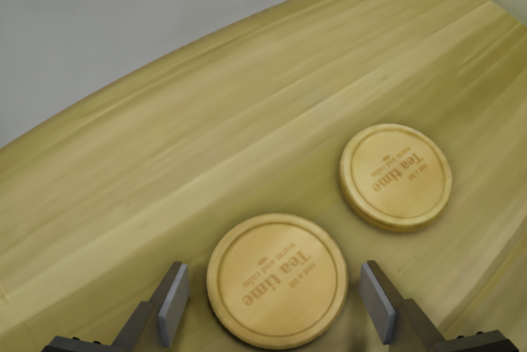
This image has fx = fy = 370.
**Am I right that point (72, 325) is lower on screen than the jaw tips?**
yes

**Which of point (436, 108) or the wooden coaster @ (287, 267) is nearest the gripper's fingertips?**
the wooden coaster @ (287, 267)

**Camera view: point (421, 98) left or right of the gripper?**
right

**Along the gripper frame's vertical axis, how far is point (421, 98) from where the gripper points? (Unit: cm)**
9.2 cm up

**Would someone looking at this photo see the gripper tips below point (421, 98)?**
yes

